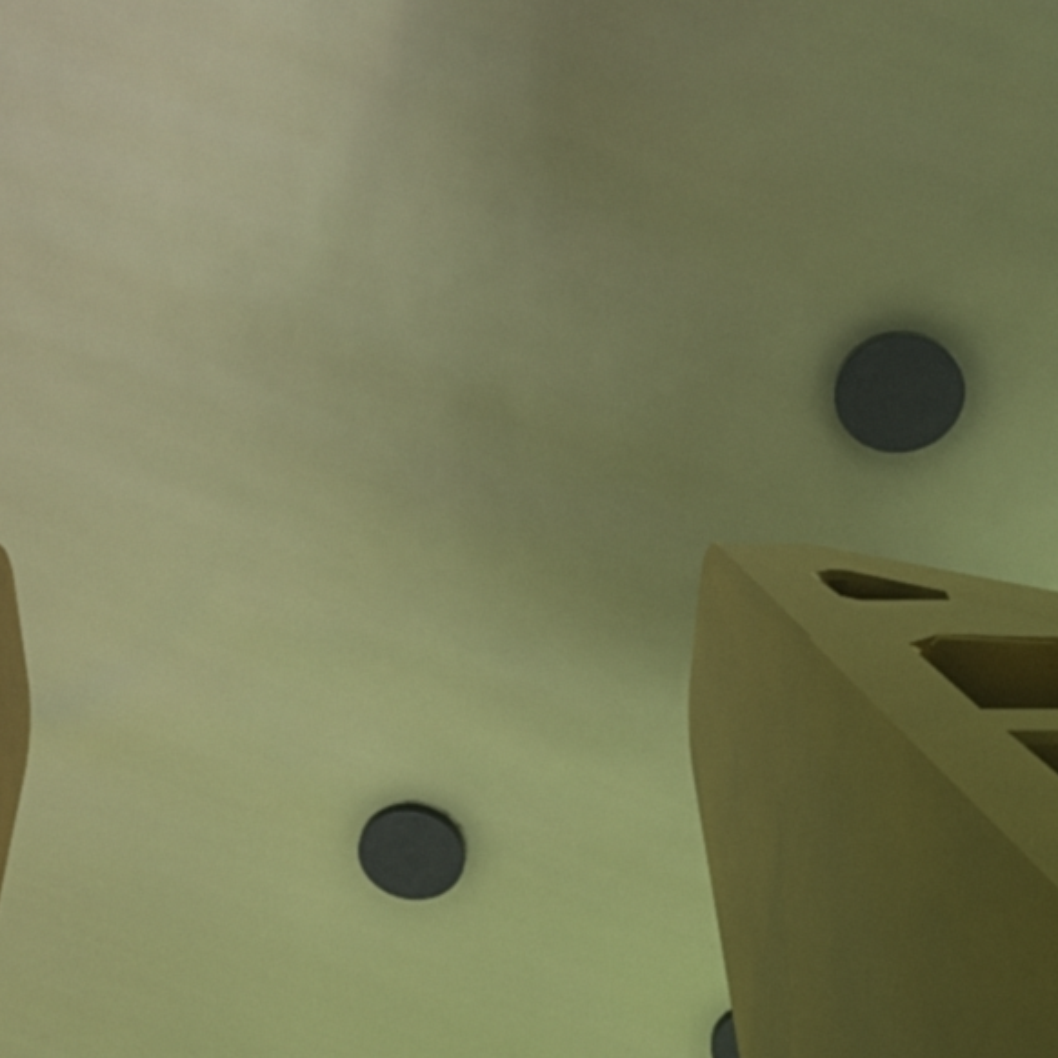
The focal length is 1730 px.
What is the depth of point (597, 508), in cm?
27.9
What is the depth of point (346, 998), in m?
0.325
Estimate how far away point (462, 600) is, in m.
0.289
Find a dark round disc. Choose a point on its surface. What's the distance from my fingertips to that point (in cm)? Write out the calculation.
Where the fingertips would meet: at (358, 632), depth ≈ 10.0 cm
Dark round disc: at (884, 402), depth ≈ 26.1 cm
Forward = object depth - fingertip depth = 26.1 - 10.0 = 16.1 cm
Right of the fingertips ≈ 7.5 cm
Down from the fingertips ≈ -1.5 cm
Total distance = √(forward² + right² + down²) = √(16.1² + 7.5² + (-1.5)²) = 17.8 cm
